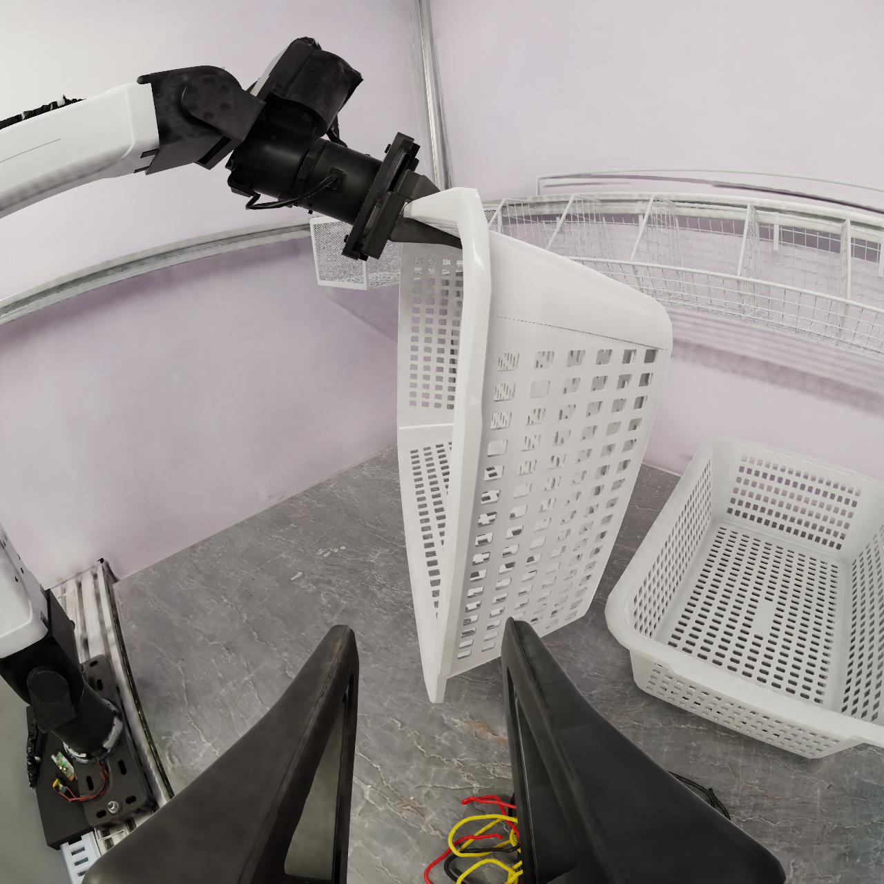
[request] For the fingertips to meet the white plastic basket near (494, 371), what sideways, vertical and forward/back shift is required?
a: left by 23 mm, then down by 43 mm, then forward by 69 mm
b: left by 23 mm, then up by 43 mm, then forward by 69 mm
c: right by 23 mm, then down by 43 mm, then forward by 69 mm
d: right by 23 mm, then up by 43 mm, then forward by 69 mm
[reply] d
[request] Robot: what's my move to point (799, 666) in my own frame, on all axes?
a: right by 332 mm, then down by 222 mm, then forward by 74 mm
b: right by 332 mm, then up by 222 mm, then forward by 74 mm
c: left by 332 mm, then down by 222 mm, then forward by 74 mm
d: left by 332 mm, then up by 222 mm, then forward by 74 mm
[reply] a
[request] In gripper-forward terms, how far away is the white wire rack near (861, 305) from the tips?
a: 119 mm
b: 308 mm
c: 191 mm
[reply] c
[request] Point (320, 129): offset from the fingertips, in the hand frame?
a: right by 83 mm, then down by 175 mm, then forward by 308 mm
b: left by 83 mm, then up by 175 mm, then forward by 308 mm
c: right by 83 mm, then up by 175 mm, then forward by 308 mm
d: left by 83 mm, then down by 175 mm, then forward by 308 mm
[reply] b
